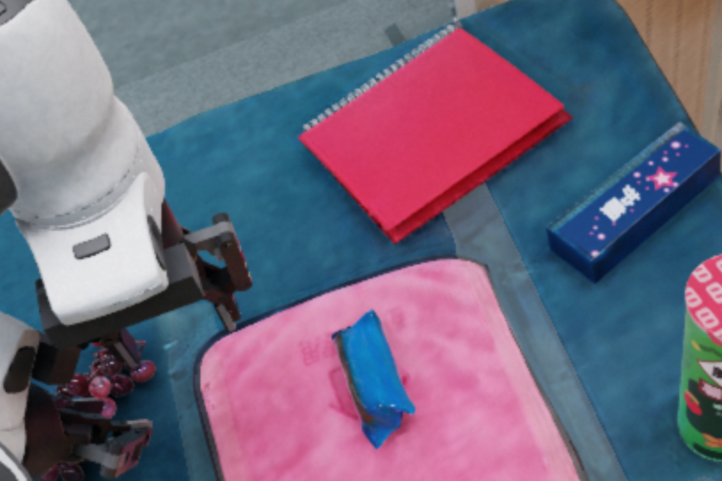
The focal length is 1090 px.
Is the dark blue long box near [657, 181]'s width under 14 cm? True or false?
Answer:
true
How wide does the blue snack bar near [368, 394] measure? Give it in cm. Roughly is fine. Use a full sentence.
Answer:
Side to side, the width of the blue snack bar near [368, 394] is about 5 cm.
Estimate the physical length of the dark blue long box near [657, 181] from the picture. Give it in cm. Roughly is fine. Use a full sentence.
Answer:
The longest visible dimension of the dark blue long box near [657, 181] is 17 cm.
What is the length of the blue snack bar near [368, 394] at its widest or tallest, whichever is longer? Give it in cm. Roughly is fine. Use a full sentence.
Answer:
At its longest, the blue snack bar near [368, 394] measures roughly 10 cm.
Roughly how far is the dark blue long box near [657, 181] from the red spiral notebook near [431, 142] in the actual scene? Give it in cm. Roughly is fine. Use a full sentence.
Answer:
In the real scene, the dark blue long box near [657, 181] and the red spiral notebook near [431, 142] are separated by 22 cm, point to point.
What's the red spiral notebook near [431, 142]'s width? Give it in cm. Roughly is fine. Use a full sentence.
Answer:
The breadth of the red spiral notebook near [431, 142] is about 22 cm.
